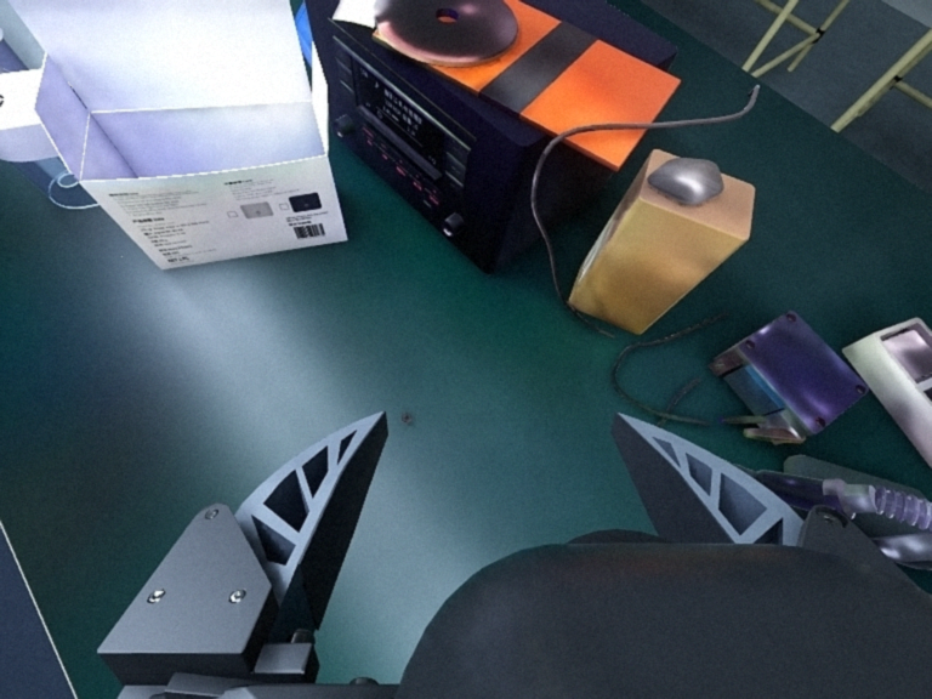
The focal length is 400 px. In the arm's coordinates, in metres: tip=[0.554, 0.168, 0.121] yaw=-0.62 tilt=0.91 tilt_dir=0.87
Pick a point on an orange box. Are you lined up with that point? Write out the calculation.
Orange box: at (539, 86)
Where the gripper would land if lowered vertically: (457, 483)
Error right in the image ~ 0.043 m
Error up in the image ~ 0.259 m
Image right, in the arm's axes = (cos(yaw), sin(yaw)) = (cos(-0.62), sin(-0.62)) = (0.814, -0.581)
Image up, in the arm's axes = (-sin(yaw), cos(yaw)) = (0.581, 0.814)
Move = error right * image right + error up * image up = 0.043 * (0.814, -0.581) + 0.259 * (0.581, 0.814) = (0.185, 0.186) m
New position = tip + move = (0.554, 0.168) + (0.185, 0.186) = (0.739, 0.354) m
Length of the move = sqrt(0.185**2 + 0.186**2) = 0.262 m
Lined up (within 0.02 m)? 0.262 >= 0.02, so no
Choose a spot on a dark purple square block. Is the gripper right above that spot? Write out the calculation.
Dark purple square block: at (816, 392)
Where the gripper would land if lowered vertically: (457, 483)
Error right in the image ~ 0.314 m
Error up in the image ~ 0.077 m
Image right, in the arm's axes = (cos(yaw), sin(yaw)) = (cos(-0.62), sin(-0.62)) = (0.814, -0.581)
Image up, in the arm's axes = (-sin(yaw), cos(yaw)) = (0.581, 0.814)
Move = error right * image right + error up * image up = 0.314 * (0.814, -0.581) + 0.077 * (0.581, 0.814) = (0.300, -0.120) m
New position = tip + move = (0.554, 0.168) + (0.300, -0.120) = (0.854, 0.048) m
Length of the move = sqrt(0.300**2 + (-0.120)**2) = 0.323 m
Lined up (within 0.02 m)? 0.323 >= 0.02, so no
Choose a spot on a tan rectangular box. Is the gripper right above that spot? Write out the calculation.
Tan rectangular box: at (624, 282)
Where the gripper would land if lowered vertically: (457, 483)
Error right in the image ~ 0.137 m
Error up in the image ~ 0.161 m
Image right, in the arm's axes = (cos(yaw), sin(yaw)) = (cos(-0.62), sin(-0.62)) = (0.814, -0.581)
Image up, in the arm's axes = (-sin(yaw), cos(yaw)) = (0.581, 0.814)
Move = error right * image right + error up * image up = 0.137 * (0.814, -0.581) + 0.161 * (0.581, 0.814) = (0.205, 0.051) m
New position = tip + move = (0.554, 0.168) + (0.205, 0.051) = (0.759, 0.219) m
Length of the move = sqrt(0.205**2 + 0.051**2) = 0.211 m
Lined up (within 0.02 m)? 0.211 >= 0.02, so no
